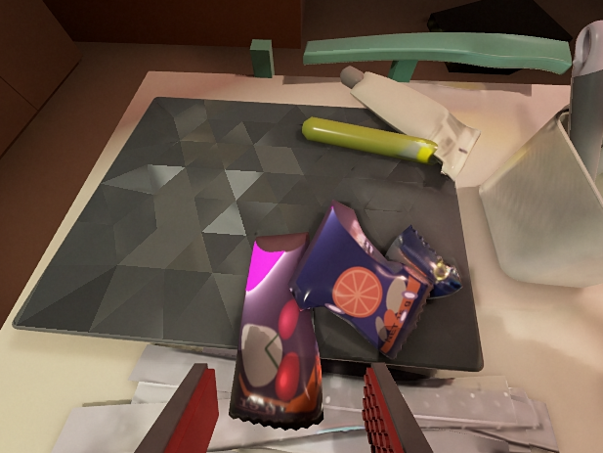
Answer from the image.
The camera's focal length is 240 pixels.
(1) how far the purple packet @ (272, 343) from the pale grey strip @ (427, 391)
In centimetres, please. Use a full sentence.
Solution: The distance from the purple packet @ (272, 343) to the pale grey strip @ (427, 391) is 10.7 cm.
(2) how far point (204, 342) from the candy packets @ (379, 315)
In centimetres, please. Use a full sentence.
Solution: The distance from point (204, 342) to the candy packets @ (379, 315) is 9.4 cm.
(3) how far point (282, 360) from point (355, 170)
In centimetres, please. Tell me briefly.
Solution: The distance from point (282, 360) to point (355, 170) is 13.4 cm.
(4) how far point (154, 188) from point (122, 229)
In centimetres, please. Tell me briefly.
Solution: The distance from point (154, 188) to point (122, 229) is 3.5 cm.
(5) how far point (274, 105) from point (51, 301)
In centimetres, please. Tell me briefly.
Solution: The distance from point (274, 105) to point (51, 301) is 20.6 cm.
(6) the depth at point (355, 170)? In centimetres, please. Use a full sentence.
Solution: The distance between the camera and point (355, 170) comes out to 17.8 cm.
